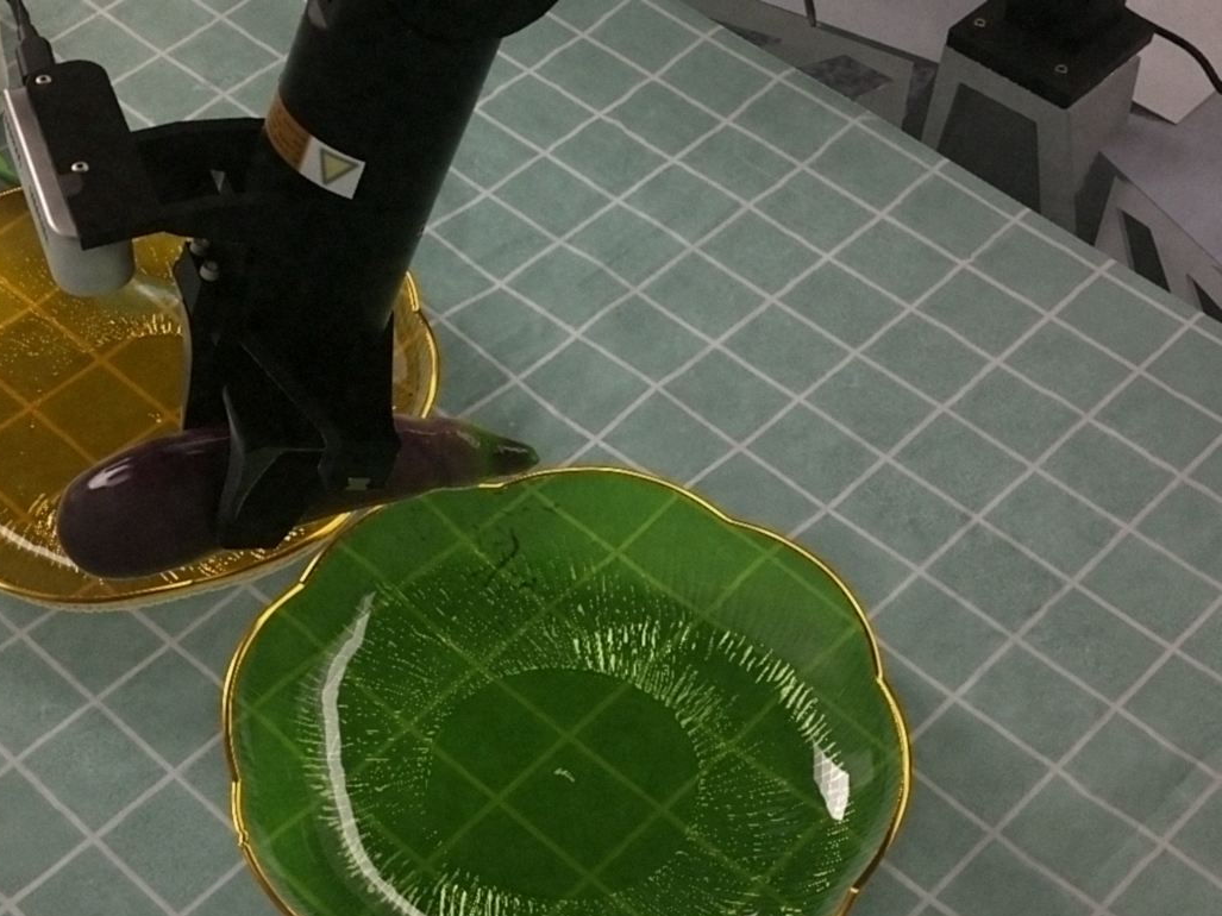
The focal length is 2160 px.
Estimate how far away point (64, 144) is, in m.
0.649
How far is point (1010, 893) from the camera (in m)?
0.783
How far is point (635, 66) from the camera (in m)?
1.076
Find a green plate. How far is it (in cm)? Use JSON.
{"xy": [488, 742], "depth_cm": 82.4}
